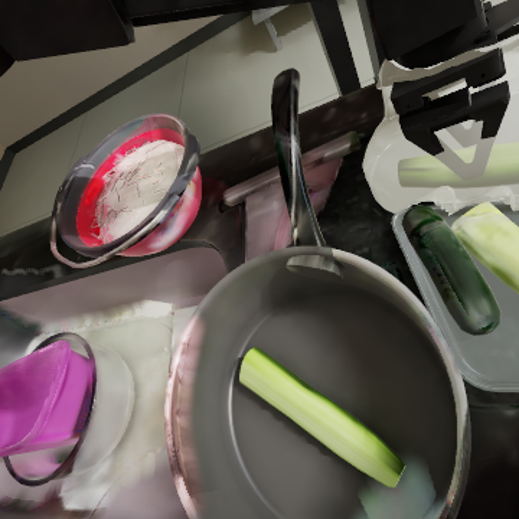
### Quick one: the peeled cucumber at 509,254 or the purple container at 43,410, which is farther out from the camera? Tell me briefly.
The purple container, it's more distant.

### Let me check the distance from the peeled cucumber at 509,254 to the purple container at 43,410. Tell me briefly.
I'd say 21.9 inches.

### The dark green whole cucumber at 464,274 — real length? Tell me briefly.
It measures roughly 4.6 inches.

